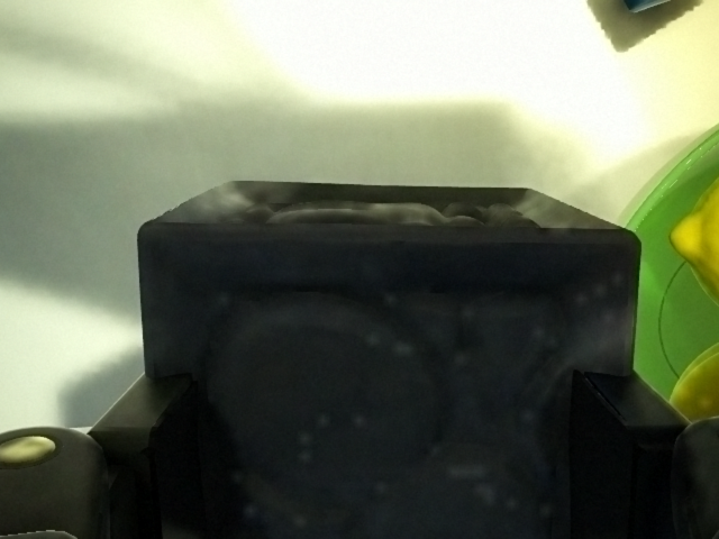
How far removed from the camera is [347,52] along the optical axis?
0.759ft

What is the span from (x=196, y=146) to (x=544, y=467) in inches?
6.93

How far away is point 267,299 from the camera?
8.8 centimetres

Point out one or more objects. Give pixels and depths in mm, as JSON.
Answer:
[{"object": "grey block", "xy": [448, 304], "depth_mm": 87}]

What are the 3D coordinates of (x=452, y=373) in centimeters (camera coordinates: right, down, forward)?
(1.1, 1.2, 8.9)

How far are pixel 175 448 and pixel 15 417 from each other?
0.673 ft

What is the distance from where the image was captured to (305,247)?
8.4cm

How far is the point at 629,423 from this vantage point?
0.072m

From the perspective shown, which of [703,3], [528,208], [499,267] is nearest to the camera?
[499,267]

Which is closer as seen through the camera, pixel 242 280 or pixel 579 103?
pixel 242 280

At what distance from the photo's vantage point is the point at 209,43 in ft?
0.762

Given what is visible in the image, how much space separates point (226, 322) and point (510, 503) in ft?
0.127

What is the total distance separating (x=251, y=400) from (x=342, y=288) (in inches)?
0.64

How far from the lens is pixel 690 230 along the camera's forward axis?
20.8 cm

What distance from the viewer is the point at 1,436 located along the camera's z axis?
0.209ft

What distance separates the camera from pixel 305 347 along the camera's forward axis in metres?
0.087

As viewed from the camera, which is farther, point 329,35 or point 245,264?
point 329,35

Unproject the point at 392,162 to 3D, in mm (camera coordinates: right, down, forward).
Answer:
(10, -33, 237)
